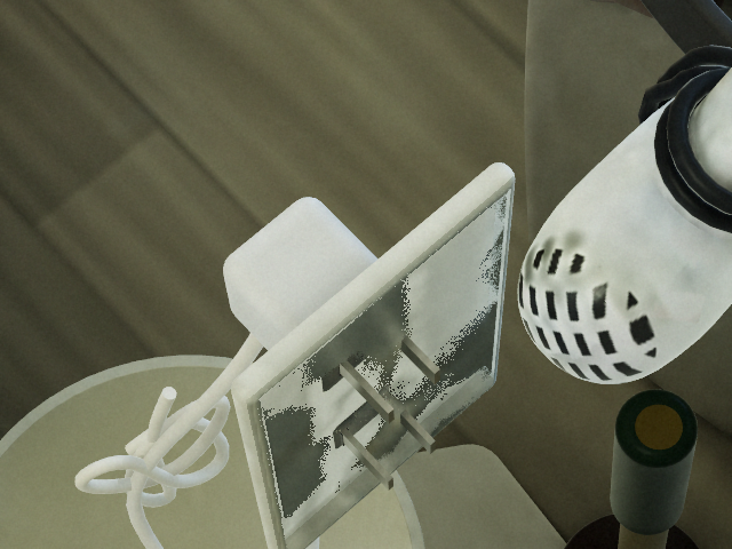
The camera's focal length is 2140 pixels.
**The plunger located at (x=647, y=428) is how far from the camera in m?**
Approx. 1.13 m.

**Of the two, the spot at (x=652, y=207) and the spot at (x=470, y=28), which one is farther back?**
The spot at (x=470, y=28).

**What distance separates the spot at (x=50, y=53) from the camera in m?**
Approx. 1.69 m.

**What is the distance between the camera and the spot at (x=450, y=137) in m?**
Approx. 1.66 m.

**Could you check if the spot at (x=594, y=42) is closer to the camera than 2.5 m?**
Yes.

